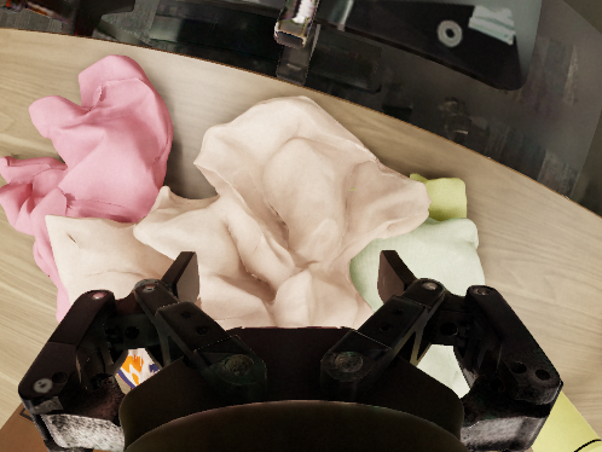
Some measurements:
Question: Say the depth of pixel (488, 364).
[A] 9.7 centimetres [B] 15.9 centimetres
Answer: [A] 9.7 centimetres

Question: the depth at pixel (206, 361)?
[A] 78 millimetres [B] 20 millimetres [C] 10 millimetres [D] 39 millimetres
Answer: [A] 78 millimetres

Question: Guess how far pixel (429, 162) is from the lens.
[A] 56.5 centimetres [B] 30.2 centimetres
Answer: [B] 30.2 centimetres

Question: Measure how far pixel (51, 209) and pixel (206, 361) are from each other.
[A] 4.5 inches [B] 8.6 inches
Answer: [B] 8.6 inches

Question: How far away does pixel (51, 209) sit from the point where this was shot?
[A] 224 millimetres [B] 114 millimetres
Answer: [A] 224 millimetres

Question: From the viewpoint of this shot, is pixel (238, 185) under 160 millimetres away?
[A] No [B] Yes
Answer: [A] No

